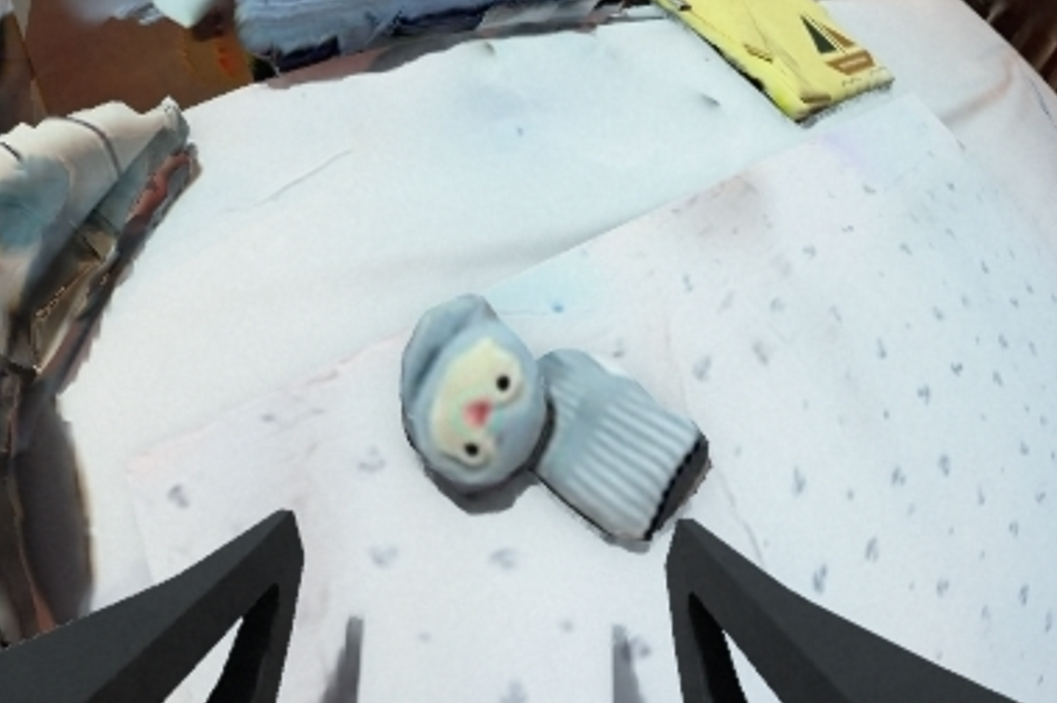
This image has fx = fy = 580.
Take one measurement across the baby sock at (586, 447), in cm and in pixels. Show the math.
True size ≈ 10.1 cm
Endpoints: (401, 360), (690, 496)
Size in pixels = √((690 − 401)² + (496 − 360)²) = 319 px
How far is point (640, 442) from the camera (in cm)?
17.6
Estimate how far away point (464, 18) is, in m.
0.287
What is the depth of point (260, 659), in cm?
8.3
